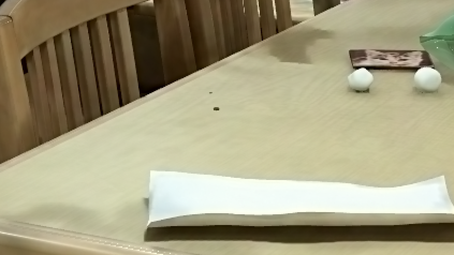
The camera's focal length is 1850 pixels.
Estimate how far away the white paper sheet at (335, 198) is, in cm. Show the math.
Real size ≈ 28.0 cm
Edge pixels: (149, 198), (449, 198)
Size in the image = 449 - 149 = 300 px
Distance from the camera = focal length · real size / size in the image = 1850 · 28.0 / 300 = 172.7 cm
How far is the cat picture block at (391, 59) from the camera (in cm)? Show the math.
Real size ≈ 9.8 cm
Edge pixels: (351, 59), (431, 59)
Size in the image = 431 - 351 = 80 px
Distance from the camera = focal length · real size / size in the image = 1850 · 9.8 / 80 = 226.6 cm
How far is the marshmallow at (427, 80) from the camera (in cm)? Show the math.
Real size ≈ 3.2 cm
Edge pixels: (414, 80), (441, 80)
Size in the image = 441 - 414 = 27 px
Distance from the camera = focal length · real size / size in the image = 1850 · 3.2 / 27 = 219.3 cm
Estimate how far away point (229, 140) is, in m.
1.94
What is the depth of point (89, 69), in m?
2.27
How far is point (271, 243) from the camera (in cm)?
163.2
